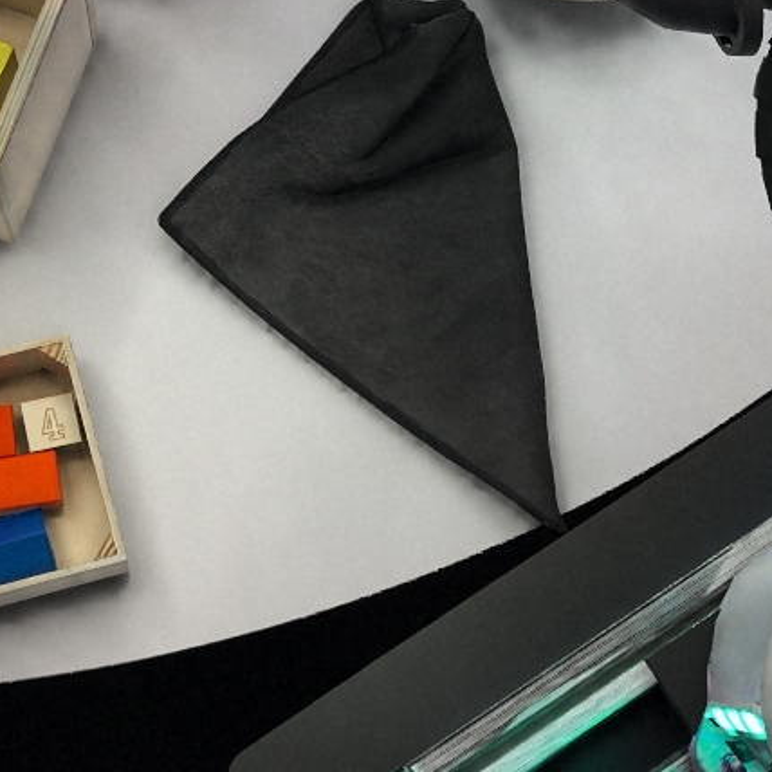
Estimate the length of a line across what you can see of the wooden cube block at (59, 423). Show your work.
Actual size ≈ 3.0 cm
Edge pixels: (25, 431), (79, 420)
Size in pixels = √((79 − 25)² + (431 − 420)²) = 55 px
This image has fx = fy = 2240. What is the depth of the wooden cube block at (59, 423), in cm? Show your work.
Distance from the camera = focal length × actual size / size in pixels = 2240 × 3.0 / 55 = 122.2 cm
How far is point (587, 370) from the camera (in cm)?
133.9
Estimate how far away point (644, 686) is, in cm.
117.1
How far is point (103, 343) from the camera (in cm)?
130.4
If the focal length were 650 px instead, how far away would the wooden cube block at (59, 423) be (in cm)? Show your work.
Distance from the camera = focal length × actual size / size in pixels = 650 × 3.0 / 55 = 35.5 cm
